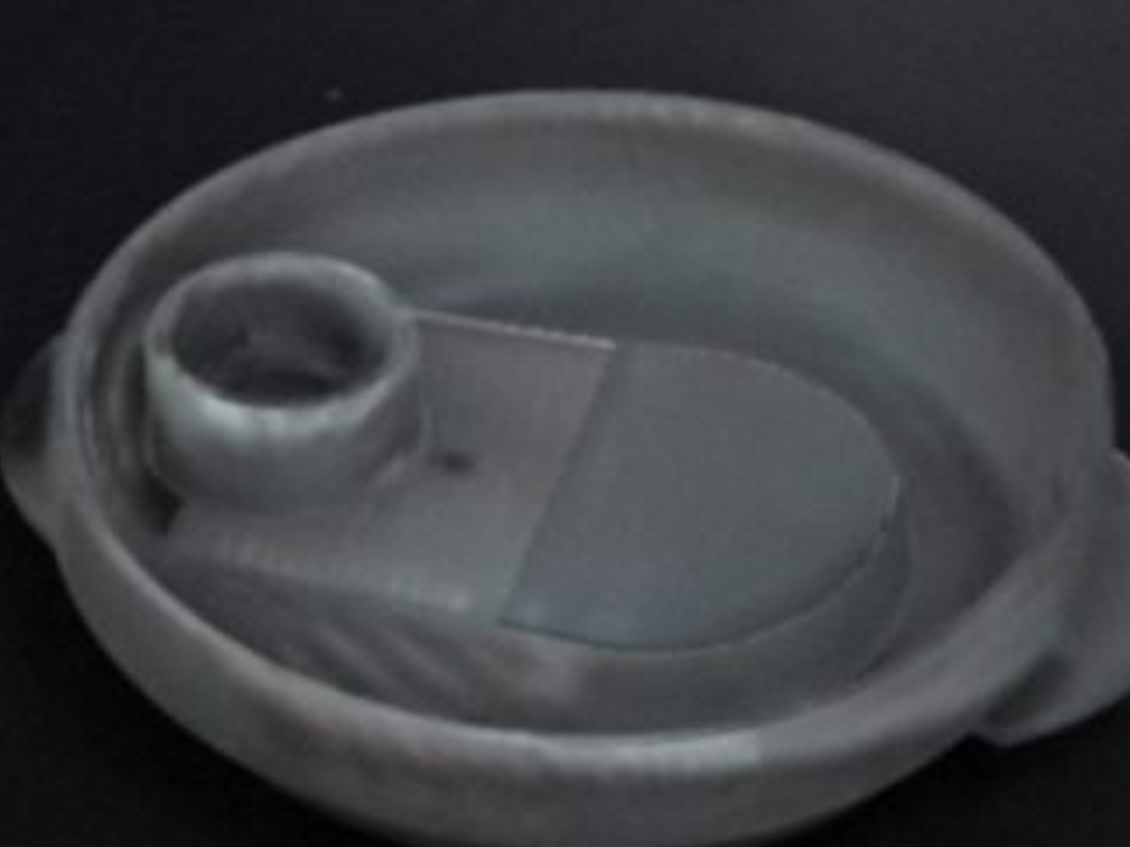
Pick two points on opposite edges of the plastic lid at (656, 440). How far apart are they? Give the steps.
Physical size ≈ 8.8 cm
Edge pixels: (116, 659), (1066, 276)
Apparent size = √((1066 - 116)² + (659 - 276)²) = 1024 px
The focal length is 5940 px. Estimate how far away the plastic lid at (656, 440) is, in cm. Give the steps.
Distance from the camera = focal length · physical size / apparent size = 5940 · 8.8 / 1024 = 51.0 cm
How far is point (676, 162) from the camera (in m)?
0.52
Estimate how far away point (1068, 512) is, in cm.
46.9
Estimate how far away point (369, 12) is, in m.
0.56
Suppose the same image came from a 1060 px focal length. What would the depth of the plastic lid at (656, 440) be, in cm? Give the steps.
Distance from the camera = focal length · physical size / apparent size = 1060 · 8.8 / 1024 = 9.1 cm
